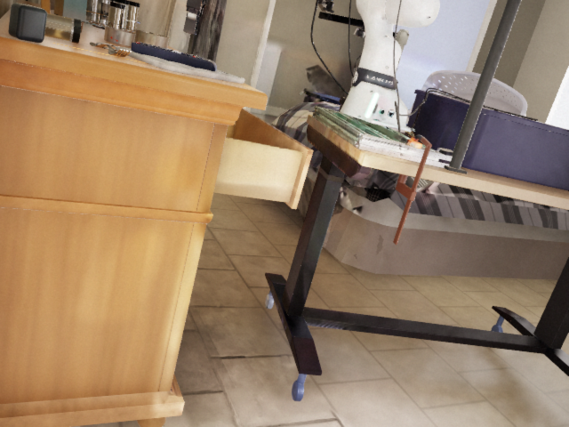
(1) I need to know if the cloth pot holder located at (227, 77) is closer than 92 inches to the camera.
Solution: Yes.
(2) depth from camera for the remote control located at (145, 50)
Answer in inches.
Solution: 40.4 inches.
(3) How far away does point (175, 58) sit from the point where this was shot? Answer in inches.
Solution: 40.7 inches.
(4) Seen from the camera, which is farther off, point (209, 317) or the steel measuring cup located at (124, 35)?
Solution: Point (209, 317).
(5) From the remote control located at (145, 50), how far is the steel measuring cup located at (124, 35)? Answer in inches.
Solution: 9.8 inches.
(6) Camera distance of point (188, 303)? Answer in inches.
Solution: 46.2 inches.
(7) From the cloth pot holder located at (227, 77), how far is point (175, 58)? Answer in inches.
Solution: 4.4 inches.
